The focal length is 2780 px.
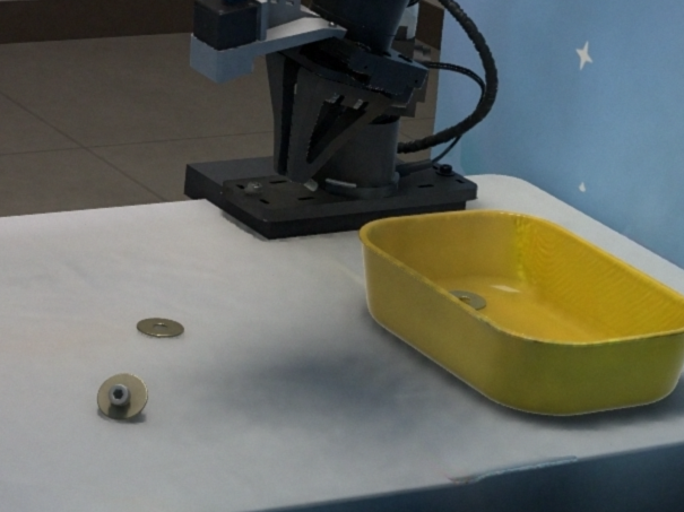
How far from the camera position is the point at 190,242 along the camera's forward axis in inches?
81.05

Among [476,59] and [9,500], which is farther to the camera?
[476,59]

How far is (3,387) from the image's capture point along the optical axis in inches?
69.47

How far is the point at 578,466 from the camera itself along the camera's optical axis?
1759mm

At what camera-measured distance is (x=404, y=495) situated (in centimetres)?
168.4

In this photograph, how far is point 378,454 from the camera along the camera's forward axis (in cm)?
172.7

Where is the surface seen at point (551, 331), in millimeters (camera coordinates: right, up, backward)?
(147, -53, -1953)

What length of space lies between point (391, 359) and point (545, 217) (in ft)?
1.189

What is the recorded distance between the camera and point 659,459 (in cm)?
179.5

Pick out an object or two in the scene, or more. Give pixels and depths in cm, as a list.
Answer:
- yellow tub (606, 329): 194.6 cm
- washer (139, 397): 173.6 cm

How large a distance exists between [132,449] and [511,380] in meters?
0.262

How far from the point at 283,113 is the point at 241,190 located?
13.93 inches

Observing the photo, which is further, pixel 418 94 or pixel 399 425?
pixel 418 94

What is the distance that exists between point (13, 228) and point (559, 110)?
476 mm

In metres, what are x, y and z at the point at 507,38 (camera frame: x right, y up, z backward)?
(0.137, 0.180, -2.300)

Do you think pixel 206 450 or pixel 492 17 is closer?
pixel 206 450

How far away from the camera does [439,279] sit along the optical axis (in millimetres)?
2001

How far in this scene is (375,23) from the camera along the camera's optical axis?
5.657 ft
